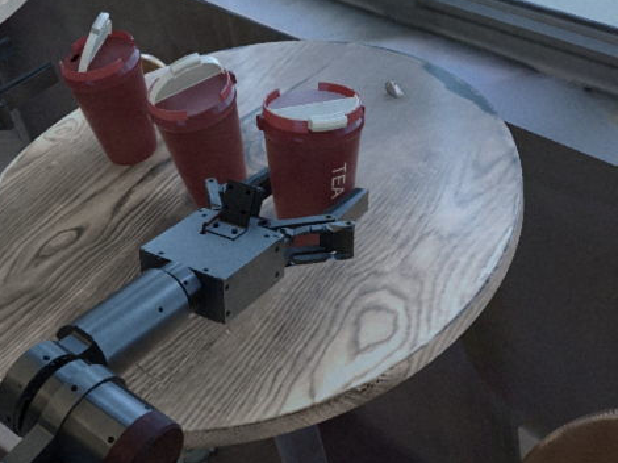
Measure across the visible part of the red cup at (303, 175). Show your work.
Physical size ≈ 7.4 cm
Edges: (269, 177), (356, 174)
Apparent size = √((356 - 269)² + (177 - 174)²) = 87 px
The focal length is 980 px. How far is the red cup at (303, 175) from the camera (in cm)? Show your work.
Depth = focal length × physical size / apparent size = 980 × 7.4 / 87 = 83.4 cm
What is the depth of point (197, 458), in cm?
195.4
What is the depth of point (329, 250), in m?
0.805
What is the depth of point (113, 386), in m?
0.609
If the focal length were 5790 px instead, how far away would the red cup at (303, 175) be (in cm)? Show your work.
Depth = focal length × physical size / apparent size = 5790 × 7.4 / 87 = 492.5 cm
